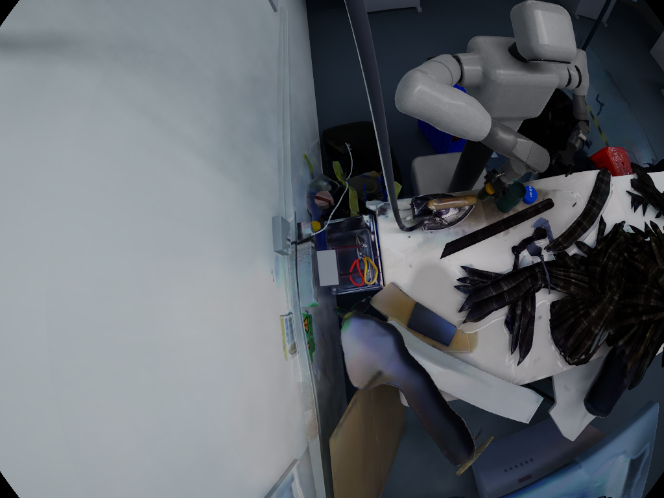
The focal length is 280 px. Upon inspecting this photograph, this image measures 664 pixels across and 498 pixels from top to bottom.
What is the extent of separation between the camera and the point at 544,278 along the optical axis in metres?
0.79

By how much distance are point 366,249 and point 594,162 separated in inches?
73.53

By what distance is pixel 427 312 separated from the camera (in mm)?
921

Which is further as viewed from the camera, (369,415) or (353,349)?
(369,415)

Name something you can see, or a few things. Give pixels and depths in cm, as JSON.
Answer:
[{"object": "clothes iron", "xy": [441, 211], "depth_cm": 95.5}, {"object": "plaid strip", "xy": [599, 201], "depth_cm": 78.9}]

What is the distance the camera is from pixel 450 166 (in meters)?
1.55

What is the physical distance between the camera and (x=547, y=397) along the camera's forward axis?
98.1cm

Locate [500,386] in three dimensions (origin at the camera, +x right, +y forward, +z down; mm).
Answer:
(605, 772, 491)

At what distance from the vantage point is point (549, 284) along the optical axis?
0.78m

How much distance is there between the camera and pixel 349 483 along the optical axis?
697 mm

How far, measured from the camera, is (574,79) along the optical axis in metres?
0.49

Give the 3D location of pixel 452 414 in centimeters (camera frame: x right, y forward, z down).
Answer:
(38.4, 71.2, 52.7)

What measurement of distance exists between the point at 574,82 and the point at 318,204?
46.12 inches

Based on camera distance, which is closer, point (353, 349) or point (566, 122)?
point (353, 349)

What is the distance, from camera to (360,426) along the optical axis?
0.80 meters

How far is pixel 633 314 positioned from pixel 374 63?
1205 millimetres

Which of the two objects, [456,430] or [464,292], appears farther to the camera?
[464,292]

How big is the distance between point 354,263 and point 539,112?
2.797 ft
